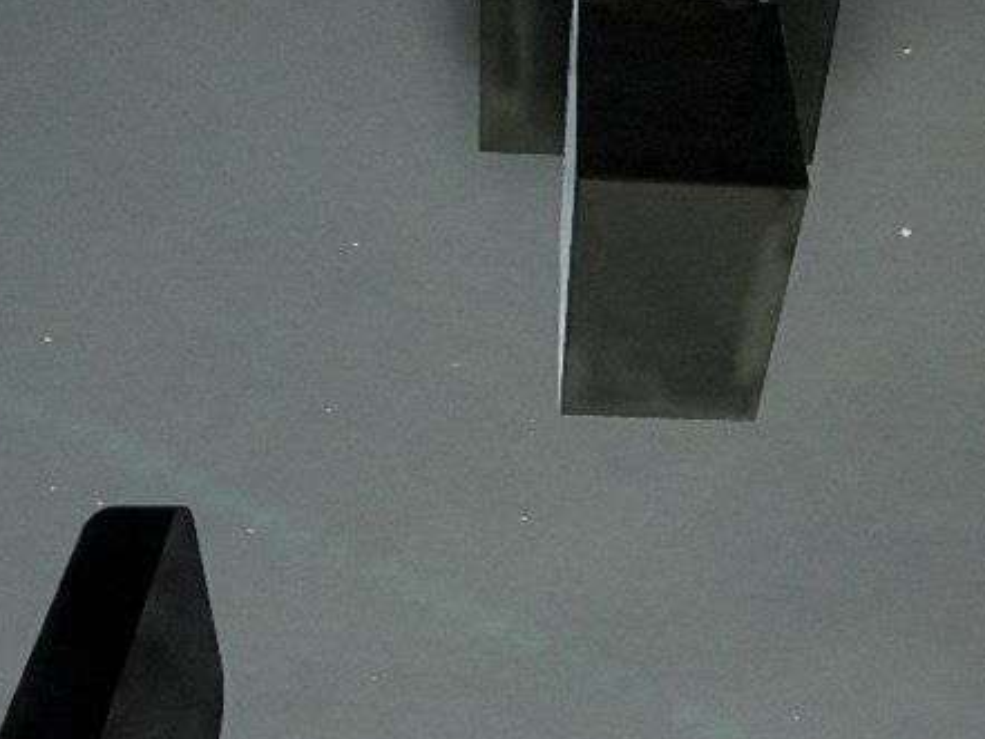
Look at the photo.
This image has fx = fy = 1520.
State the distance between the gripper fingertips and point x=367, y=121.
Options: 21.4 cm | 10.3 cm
10.3 cm
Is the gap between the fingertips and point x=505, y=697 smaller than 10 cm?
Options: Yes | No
No
